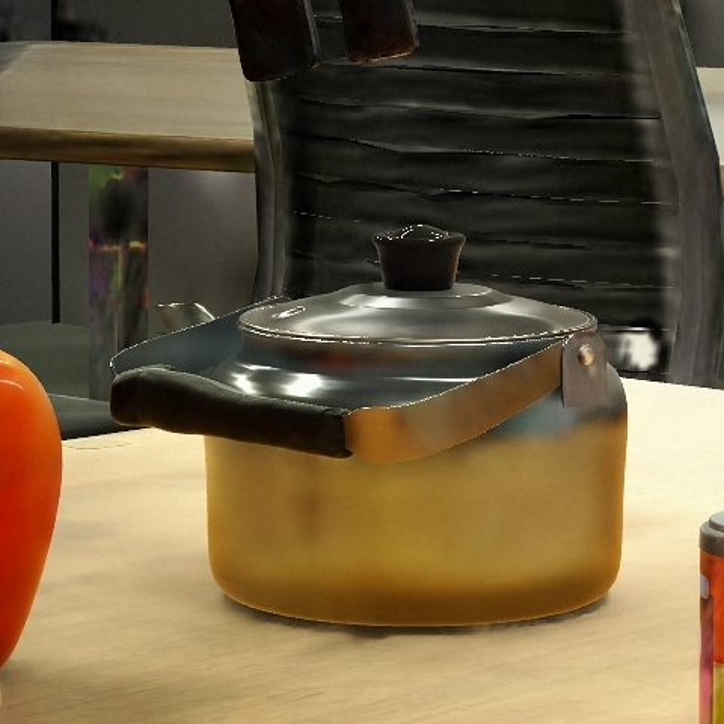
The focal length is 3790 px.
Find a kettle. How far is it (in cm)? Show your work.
Location: (412, 451)
Edges: (205, 452), (624, 480)
Size in pixels = sqrt((624 - 205)^2 + (480 - 452)^2) = 420 px
Physical size: about 11.1 cm
Distance = focal length * physical size / size in pixels = 3790 * 11.1 / 420 = 100.2 cm
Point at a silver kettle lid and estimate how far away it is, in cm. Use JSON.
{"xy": [397, 308], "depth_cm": 99.2}
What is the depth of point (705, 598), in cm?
82.1
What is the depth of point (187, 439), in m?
1.295
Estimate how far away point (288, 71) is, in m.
1.038
